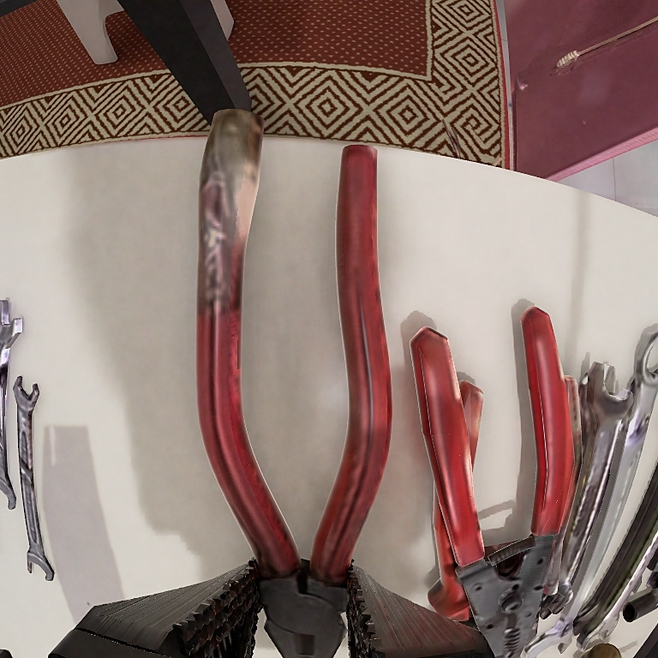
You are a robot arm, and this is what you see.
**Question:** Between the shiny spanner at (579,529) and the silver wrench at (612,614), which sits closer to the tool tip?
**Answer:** the shiny spanner

